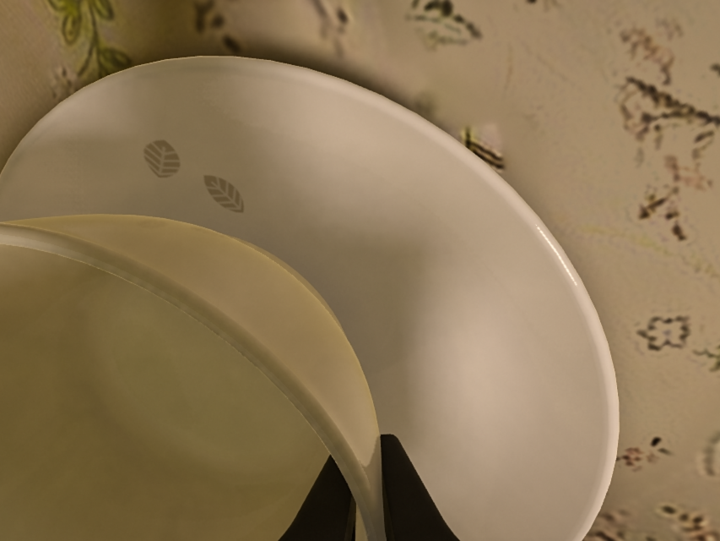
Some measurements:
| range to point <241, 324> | 2.9 inches |
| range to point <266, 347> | 2.8 inches |
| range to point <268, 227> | 5.4 inches |
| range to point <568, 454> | 4.8 inches |
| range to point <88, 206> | 5.5 inches |
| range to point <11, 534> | 5.0 inches |
